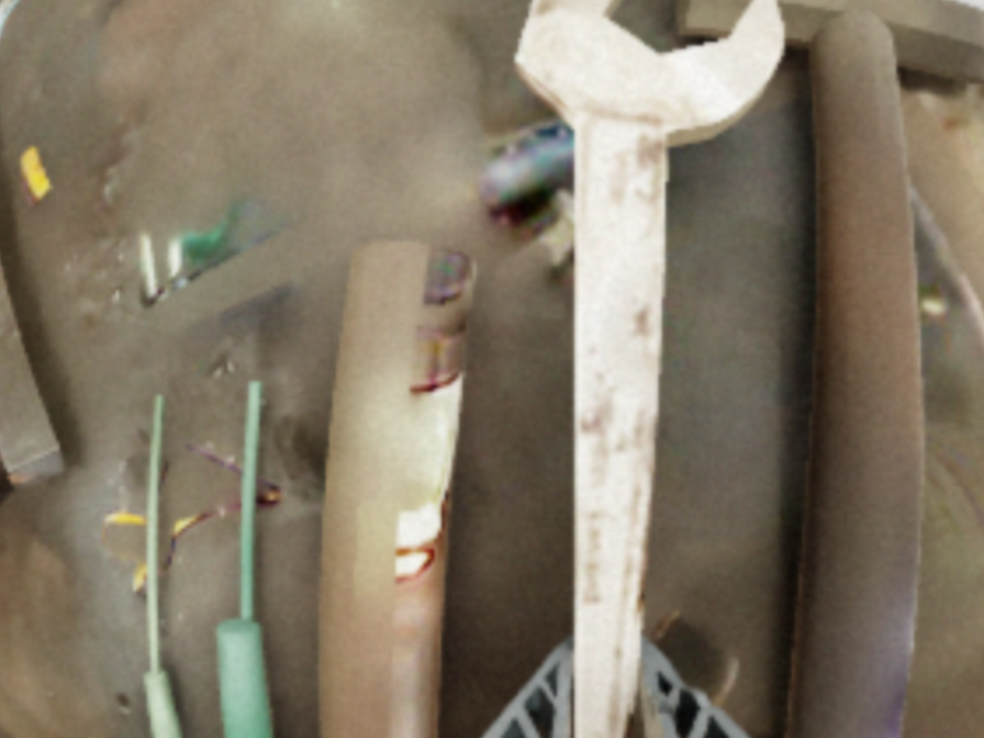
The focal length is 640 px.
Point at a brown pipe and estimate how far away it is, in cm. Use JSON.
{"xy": [390, 358], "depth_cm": 14.3}
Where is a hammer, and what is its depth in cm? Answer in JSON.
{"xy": [880, 592], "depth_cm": 14.2}
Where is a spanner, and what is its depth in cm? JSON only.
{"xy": [565, 54], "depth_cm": 11.5}
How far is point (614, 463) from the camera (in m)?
0.117
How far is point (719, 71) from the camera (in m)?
0.114
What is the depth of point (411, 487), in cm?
14.6
